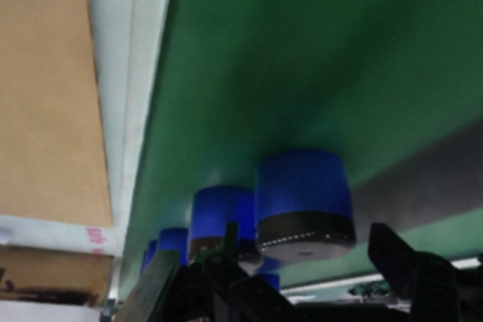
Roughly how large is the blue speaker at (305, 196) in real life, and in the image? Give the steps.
Physical size ≈ 7.1 cm
Edge pixels: (305, 148), (305, 260)
Size in pixels = 260 - 148 = 112 px
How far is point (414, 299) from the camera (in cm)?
8.5
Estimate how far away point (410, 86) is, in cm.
12.0
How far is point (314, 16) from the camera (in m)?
0.094
